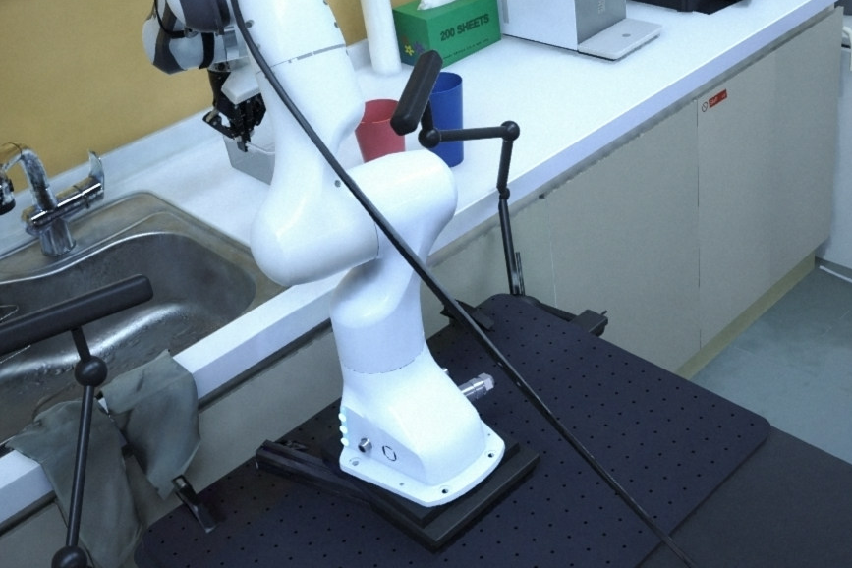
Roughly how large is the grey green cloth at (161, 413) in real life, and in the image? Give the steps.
Actual size ≈ 15.1 cm
Endpoints: (133, 369), (191, 460)
Size in the image = √((191 − 133)² + (460 − 369)²) = 108 px
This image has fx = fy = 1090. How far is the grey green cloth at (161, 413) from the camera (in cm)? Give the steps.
Depth = focal length × actual size ÷ size in the image = 1090 × 15.1 ÷ 108 = 152.4 cm
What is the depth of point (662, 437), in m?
1.446
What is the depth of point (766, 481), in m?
1.379
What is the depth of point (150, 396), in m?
1.445
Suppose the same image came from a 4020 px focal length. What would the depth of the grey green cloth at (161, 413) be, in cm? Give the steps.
Depth = focal length × actual size ÷ size in the image = 4020 × 15.1 ÷ 108 = 562.1 cm
